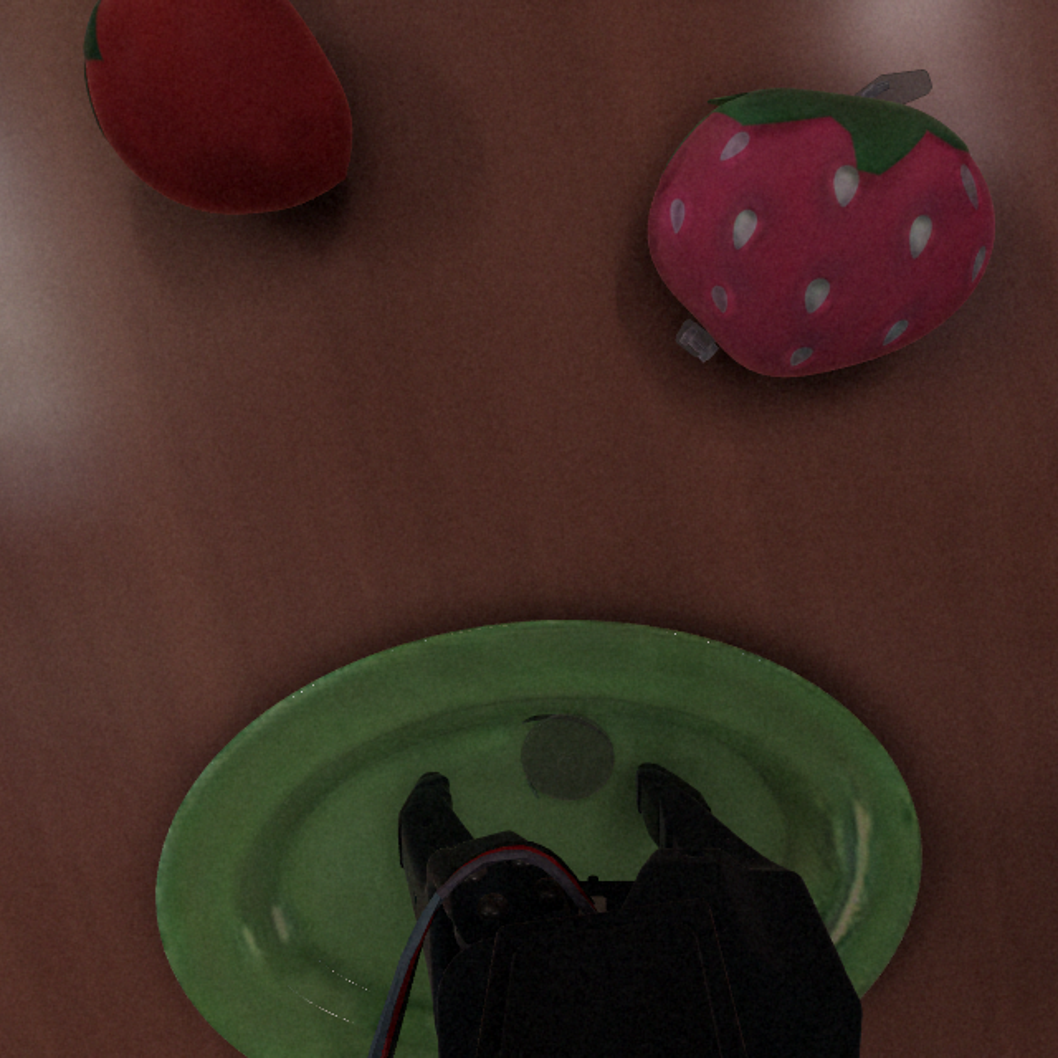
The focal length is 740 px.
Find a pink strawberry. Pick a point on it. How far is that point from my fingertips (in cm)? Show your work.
Where the fingertips would meet: pixel (587, 775), depth: about 21.1 cm
Pink strawberry: pixel (792, 197), depth: about 15.5 cm
Forward = object depth - fingertip depth = 15.5 - 21.1 = -5.6 cm
Right of the fingertips: about 4.2 cm
Down from the fingertips: about -14.0 cm
Straight-line distance = sqrt(forward^2 + right^2 + down^2) = sqrt((-5.6)^2 + 4.2^2 + (-14.0)^2) = 15.7 cm
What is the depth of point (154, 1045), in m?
0.25
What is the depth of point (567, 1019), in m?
0.09
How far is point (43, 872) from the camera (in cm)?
23.7
